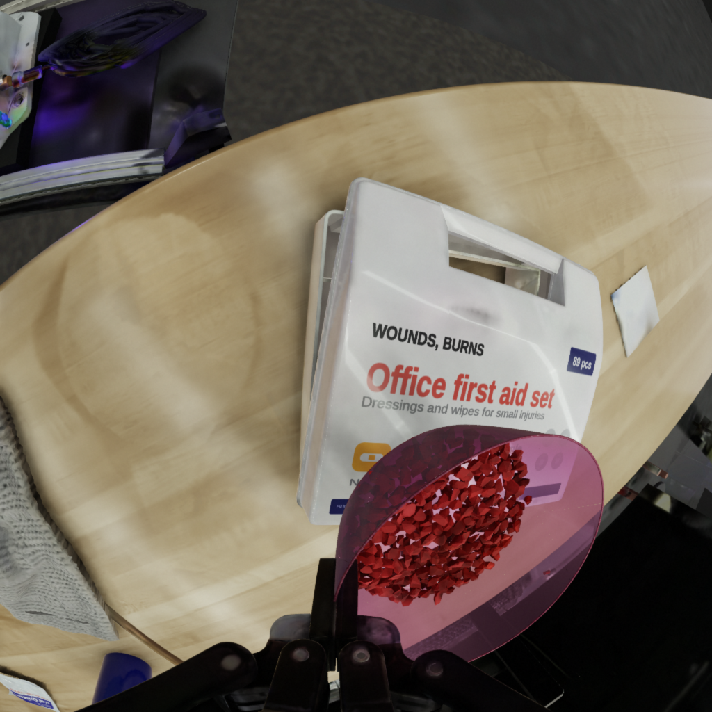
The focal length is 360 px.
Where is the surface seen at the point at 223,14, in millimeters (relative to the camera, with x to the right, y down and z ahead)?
(-154, -397, 269)

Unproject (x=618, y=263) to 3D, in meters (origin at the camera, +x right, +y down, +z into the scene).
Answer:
(0.308, -0.109, 0.339)

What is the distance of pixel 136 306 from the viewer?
0.685ft

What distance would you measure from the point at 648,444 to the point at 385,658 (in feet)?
2.08

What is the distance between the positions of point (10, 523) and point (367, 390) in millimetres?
327

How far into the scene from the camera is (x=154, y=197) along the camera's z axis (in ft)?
0.64

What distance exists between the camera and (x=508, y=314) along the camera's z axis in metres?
0.21

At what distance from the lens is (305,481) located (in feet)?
0.68

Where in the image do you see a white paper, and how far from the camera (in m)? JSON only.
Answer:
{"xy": [633, 313], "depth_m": 0.364}

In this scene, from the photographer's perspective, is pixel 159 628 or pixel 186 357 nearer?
pixel 186 357

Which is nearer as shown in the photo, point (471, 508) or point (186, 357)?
point (471, 508)

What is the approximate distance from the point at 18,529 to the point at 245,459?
23.1 cm

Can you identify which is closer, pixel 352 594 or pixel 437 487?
pixel 352 594

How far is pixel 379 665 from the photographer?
6.7cm

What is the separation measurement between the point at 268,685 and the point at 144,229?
24.3 cm

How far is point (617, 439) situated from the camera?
16.47 inches

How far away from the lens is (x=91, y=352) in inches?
8.03

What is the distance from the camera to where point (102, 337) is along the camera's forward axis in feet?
0.67
